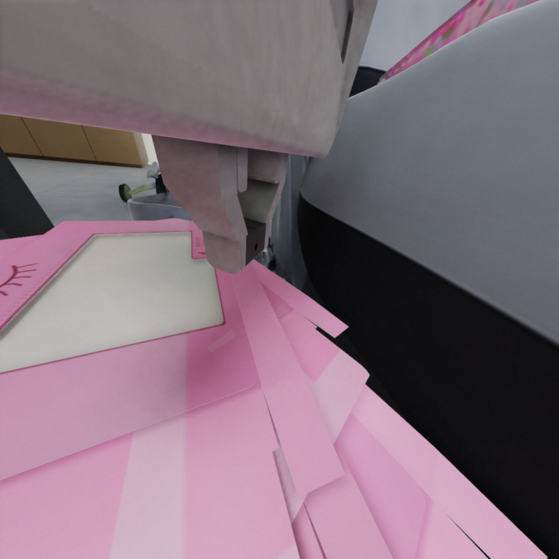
Q1. I'd like the distance from the camera to pixel (334, 349).
(A) 4.5 inches
(B) 7.5 inches
A1. A

Q2. Nearer to camera: pixel (430, 360), or pixel (263, 88)?
(A) pixel (430, 360)
(B) pixel (263, 88)
A2. B

Q3. Say the depth of pixel (366, 290).
(A) 9.2 inches
(B) 3.6 inches
(C) 5.8 inches
(D) 2.3 inches
A3. C

Q4. Pixel (440, 275) closer than pixel (545, 344)?
(A) No
(B) Yes
A4. A

Q5. Distance of pixel (473, 332) from the lens?
(A) 5.8 inches
(B) 3.5 inches
A5. B

Q6. What is the direct line distance between pixel (263, 88) and pixel (440, 275)?
(A) 2.8 inches
(B) 1.7 inches
(C) 4.7 inches
A6. C

